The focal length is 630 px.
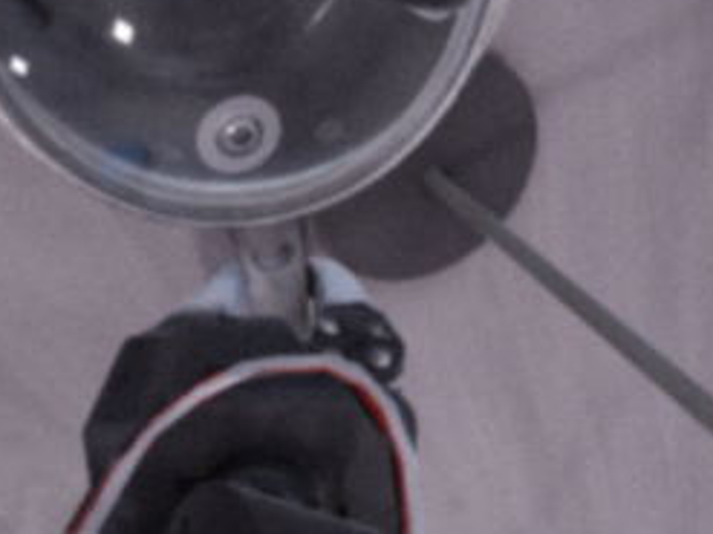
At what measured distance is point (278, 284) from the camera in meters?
0.201

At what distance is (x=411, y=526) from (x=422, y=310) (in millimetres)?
309

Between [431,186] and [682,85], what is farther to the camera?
[682,85]

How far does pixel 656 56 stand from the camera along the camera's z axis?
1.099ft

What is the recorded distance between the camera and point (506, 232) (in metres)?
0.249

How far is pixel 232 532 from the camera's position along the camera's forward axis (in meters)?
0.092

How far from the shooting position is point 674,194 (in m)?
0.403

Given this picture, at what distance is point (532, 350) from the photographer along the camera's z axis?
430 mm

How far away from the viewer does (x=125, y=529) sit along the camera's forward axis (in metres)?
0.133

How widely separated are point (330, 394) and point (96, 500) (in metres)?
0.067

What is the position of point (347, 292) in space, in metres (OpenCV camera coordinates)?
(-0.004, 0.006, 0.189)

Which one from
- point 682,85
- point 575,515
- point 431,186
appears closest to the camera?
point 431,186

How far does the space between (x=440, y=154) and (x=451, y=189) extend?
0.021m

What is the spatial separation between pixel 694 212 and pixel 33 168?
384 millimetres

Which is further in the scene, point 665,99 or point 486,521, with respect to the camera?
point 486,521

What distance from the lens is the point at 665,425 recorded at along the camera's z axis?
1.835ft

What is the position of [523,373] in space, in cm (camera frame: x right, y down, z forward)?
(10.6, 6.6, 44.0)

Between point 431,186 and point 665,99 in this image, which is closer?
point 431,186

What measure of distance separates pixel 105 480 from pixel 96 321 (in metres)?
0.240

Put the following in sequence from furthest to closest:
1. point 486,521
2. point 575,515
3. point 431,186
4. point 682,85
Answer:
point 575,515 > point 486,521 > point 682,85 > point 431,186

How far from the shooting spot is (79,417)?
307 millimetres

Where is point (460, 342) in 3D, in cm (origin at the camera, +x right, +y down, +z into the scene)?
(5.9, 4.2, 39.6)

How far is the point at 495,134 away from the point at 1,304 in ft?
0.756
